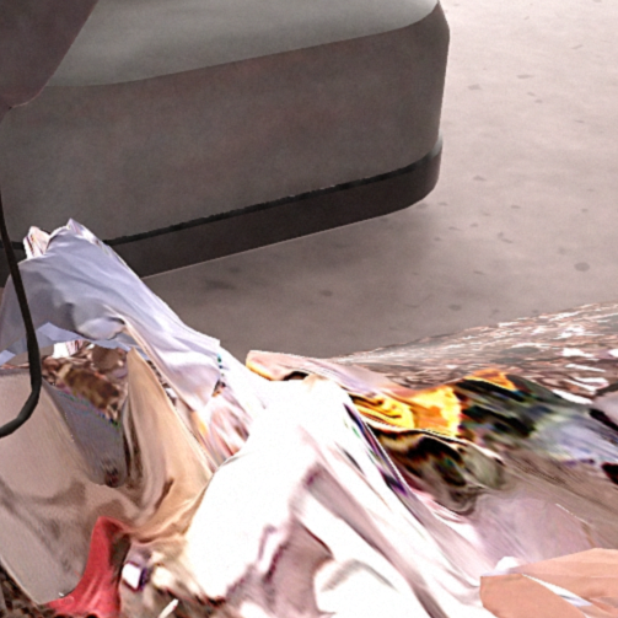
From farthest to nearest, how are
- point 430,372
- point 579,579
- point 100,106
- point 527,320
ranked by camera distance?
point 527,320
point 100,106
point 430,372
point 579,579

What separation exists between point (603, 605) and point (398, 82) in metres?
0.819

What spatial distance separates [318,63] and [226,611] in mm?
713

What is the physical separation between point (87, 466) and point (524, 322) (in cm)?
59.0

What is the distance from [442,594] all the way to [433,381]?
0.926 ft

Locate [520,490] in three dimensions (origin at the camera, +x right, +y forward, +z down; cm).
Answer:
(16.0, 147.9, 13.7)

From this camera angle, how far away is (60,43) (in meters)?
1.212

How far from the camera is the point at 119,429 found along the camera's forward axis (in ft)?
4.657

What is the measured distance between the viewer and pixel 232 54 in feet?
5.905

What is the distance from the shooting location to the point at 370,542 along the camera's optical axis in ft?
4.380

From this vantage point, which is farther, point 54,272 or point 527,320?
point 527,320

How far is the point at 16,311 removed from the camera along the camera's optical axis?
1.454 meters

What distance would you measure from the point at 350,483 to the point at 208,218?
1.784 feet

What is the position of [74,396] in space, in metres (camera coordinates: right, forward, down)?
(-0.174, 1.446, 0.065)

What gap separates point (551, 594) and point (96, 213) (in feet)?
2.395

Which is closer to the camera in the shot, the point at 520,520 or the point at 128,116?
the point at 520,520

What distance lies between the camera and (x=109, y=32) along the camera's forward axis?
1778mm

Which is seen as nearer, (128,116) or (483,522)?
(483,522)

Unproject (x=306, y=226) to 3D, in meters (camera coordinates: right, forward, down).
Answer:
(-0.002, 1.918, -0.080)

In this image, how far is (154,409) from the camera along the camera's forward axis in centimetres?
138.5

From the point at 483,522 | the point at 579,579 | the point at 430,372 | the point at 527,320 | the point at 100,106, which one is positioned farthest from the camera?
the point at 527,320

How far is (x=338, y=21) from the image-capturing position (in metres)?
1.878

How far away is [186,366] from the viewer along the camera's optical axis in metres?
1.421
